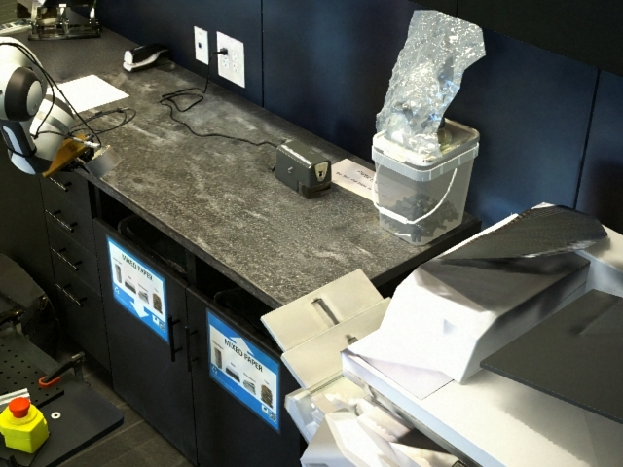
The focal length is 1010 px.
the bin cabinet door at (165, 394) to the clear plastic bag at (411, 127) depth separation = 0.59 m
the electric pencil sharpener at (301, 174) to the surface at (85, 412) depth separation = 0.63 m
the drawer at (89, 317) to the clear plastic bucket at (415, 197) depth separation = 0.81 m
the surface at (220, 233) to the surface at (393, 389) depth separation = 0.79 m
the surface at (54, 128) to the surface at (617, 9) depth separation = 0.57 m
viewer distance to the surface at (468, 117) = 2.53 m
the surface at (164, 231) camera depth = 2.61 m
